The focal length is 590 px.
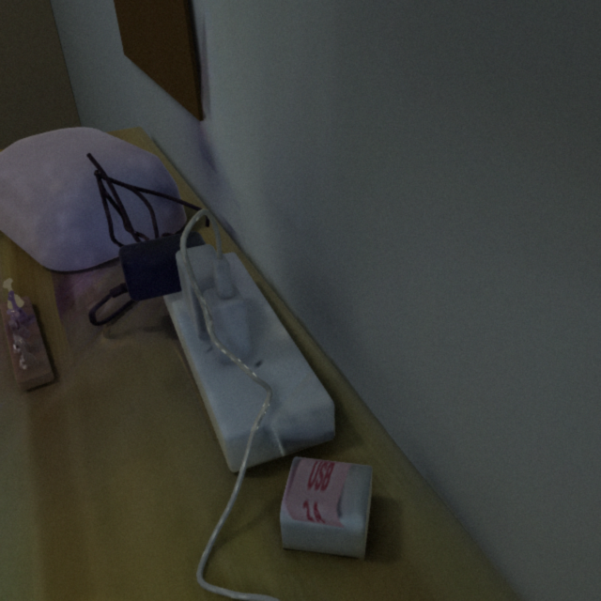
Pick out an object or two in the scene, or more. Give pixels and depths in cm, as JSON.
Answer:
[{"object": "white charging cable", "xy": [186, 231], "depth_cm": 28.8}, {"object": "black cable", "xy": [117, 200], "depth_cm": 47.6}, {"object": "brownish rectangular block", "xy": [26, 363], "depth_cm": 39.7}, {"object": "small white box", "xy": [312, 525], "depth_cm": 27.2}, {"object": "white usb plug", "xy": [223, 276], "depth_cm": 33.3}]

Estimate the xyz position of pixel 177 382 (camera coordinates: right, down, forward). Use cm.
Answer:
(-8.2, 5.5, 39.4)

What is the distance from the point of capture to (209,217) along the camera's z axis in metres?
0.312

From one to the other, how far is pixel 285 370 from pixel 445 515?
119mm

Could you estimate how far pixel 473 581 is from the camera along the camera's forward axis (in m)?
0.269

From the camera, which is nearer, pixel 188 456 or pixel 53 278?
pixel 188 456

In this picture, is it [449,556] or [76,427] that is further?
[76,427]

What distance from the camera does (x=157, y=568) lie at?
0.282 meters

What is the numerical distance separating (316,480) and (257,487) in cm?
4.8

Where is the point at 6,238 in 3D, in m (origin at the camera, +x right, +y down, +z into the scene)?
(-0.295, -0.062, 0.587)

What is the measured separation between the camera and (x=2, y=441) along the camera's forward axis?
0.355 meters

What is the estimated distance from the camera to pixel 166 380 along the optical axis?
39.6 centimetres

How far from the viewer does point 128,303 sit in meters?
0.471

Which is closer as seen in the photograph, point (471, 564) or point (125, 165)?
point (471, 564)

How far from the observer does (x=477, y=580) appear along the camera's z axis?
270mm

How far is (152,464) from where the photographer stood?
33.6 cm

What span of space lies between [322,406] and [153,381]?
13.2cm
